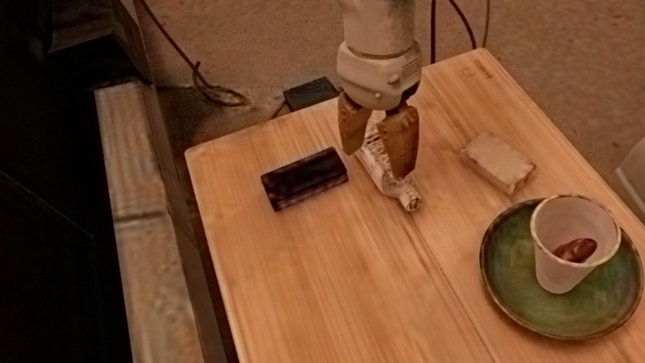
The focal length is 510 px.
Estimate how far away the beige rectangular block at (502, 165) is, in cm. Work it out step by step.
Actual size ≈ 11.0 cm
Opposite edges: (470, 141), (525, 182)
Apparent size = √((525 - 470)² + (182 - 141)²) = 69 px
Depth = focal length · actual size / apparent size = 510 · 11.0 / 69 = 81.3 cm
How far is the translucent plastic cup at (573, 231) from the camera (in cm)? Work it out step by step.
Actual size ≈ 10.8 cm
Opposite edges: (535, 262), (606, 206)
Apparent size = √((606 - 535)² + (262 - 206)²) = 90 px
Depth = focal length · actual size / apparent size = 510 · 10.8 / 90 = 61.2 cm
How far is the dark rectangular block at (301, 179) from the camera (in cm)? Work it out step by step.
Actual size ≈ 12.8 cm
Opposite edges: (267, 194), (342, 162)
Apparent size = √((342 - 267)² + (194 - 162)²) = 82 px
Depth = focal length · actual size / apparent size = 510 · 12.8 / 82 = 79.6 cm
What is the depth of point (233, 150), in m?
0.883
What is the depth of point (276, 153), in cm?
87.1
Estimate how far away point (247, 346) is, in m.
0.677
